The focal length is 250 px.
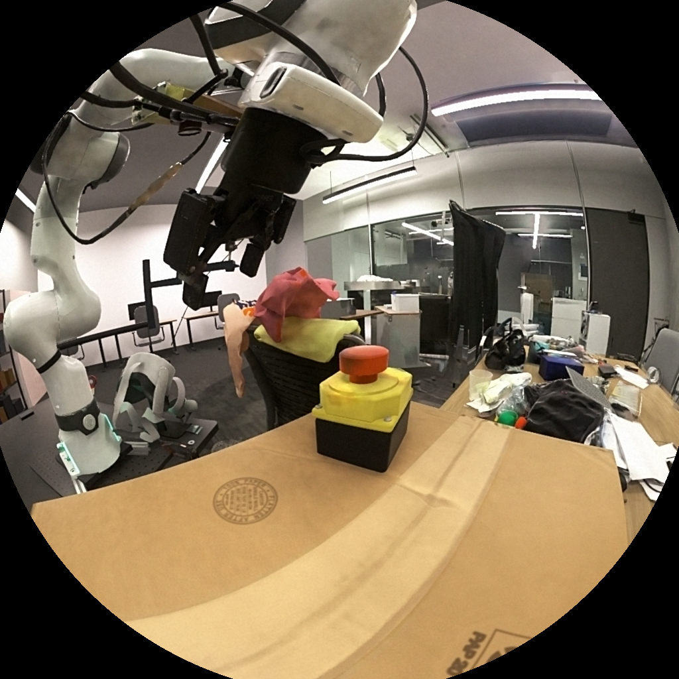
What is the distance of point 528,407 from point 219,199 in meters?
0.838

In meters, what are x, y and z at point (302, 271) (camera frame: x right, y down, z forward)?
(-0.059, -0.109, 0.382)

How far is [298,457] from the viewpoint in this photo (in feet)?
0.680

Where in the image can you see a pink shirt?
[271, 310]

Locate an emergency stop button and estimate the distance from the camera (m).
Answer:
(345, 418), 0.187 m

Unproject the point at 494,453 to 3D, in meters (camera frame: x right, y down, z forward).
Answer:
(0.145, 0.106, 0.180)

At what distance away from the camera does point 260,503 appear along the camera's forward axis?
0.149m

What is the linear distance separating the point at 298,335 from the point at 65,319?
482 mm

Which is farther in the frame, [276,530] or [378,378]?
[378,378]

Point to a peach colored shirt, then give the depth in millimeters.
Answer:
[233, 337], 440 millimeters

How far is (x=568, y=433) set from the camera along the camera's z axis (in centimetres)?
40.1

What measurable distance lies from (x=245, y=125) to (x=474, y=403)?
912 mm

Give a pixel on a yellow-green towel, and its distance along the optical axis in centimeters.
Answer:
(313, 339), 38.6 centimeters

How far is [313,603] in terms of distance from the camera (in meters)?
0.074

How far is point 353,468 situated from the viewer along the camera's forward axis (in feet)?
0.625

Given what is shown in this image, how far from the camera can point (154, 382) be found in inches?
18.24

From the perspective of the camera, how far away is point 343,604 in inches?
2.90

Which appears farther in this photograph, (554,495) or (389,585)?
(554,495)

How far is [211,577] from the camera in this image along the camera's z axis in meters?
0.080

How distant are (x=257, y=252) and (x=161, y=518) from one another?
0.879ft

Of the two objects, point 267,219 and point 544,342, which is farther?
point 544,342
